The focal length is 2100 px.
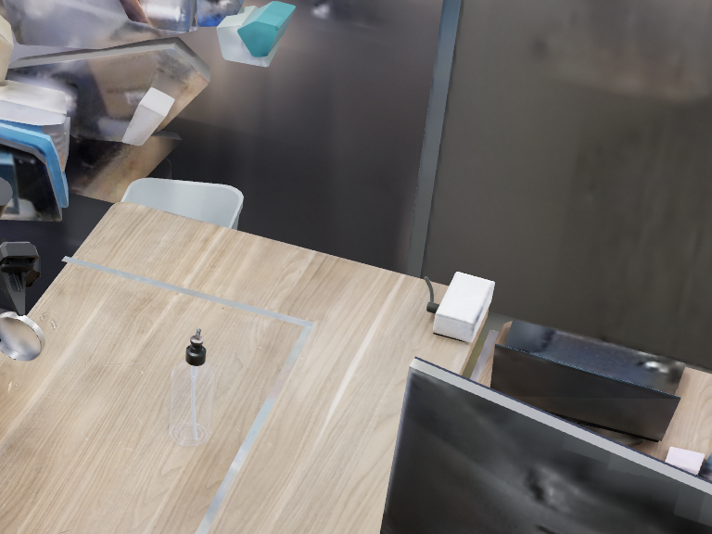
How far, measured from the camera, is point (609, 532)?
108.11 inches

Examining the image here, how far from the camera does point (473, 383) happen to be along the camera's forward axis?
278.8cm

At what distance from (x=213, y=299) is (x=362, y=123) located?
1436mm

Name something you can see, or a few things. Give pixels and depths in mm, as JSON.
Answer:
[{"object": "white power strip box", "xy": [461, 315], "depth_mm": 3606}, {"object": "dispenser bottle", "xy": [198, 414], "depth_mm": 3274}, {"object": "jar lid", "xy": [14, 328], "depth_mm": 3154}]

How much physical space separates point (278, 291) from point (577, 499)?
106.8 centimetres

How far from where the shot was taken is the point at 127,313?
3.591 m

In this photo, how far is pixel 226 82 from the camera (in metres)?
5.049

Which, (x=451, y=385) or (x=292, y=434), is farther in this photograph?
(x=292, y=434)

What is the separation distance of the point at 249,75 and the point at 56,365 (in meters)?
1.703

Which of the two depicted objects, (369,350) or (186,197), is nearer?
(369,350)

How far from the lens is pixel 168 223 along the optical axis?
12.565 feet

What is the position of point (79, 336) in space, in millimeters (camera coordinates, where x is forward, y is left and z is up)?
(3523, 465, -118)

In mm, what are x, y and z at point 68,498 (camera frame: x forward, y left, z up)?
(3189, 438, -352)

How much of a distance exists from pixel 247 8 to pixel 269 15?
13.3 centimetres

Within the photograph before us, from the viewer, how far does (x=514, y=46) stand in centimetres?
480.8

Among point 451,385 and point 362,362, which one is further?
point 362,362

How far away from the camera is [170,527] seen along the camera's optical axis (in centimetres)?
315.9

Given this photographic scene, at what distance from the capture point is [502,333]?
3721 mm
